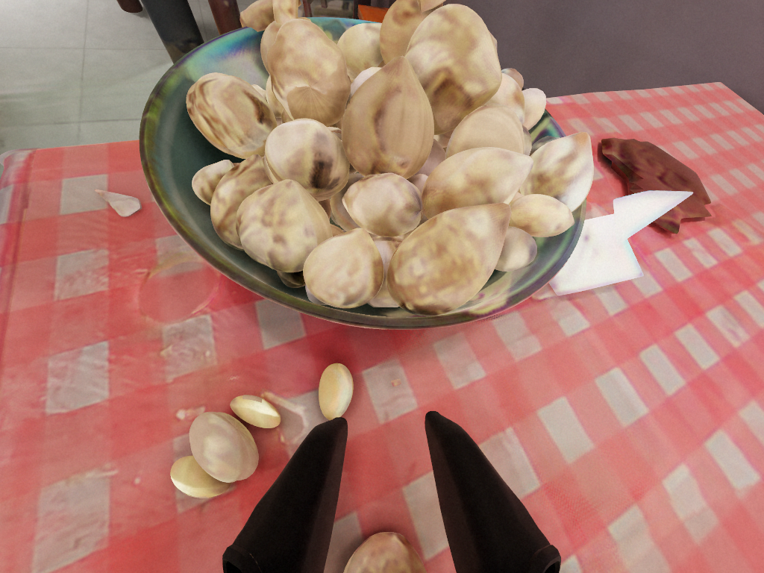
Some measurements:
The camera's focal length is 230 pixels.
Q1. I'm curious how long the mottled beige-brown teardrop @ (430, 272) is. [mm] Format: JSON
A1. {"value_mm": 58}

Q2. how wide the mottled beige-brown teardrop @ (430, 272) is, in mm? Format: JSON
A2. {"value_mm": 35}

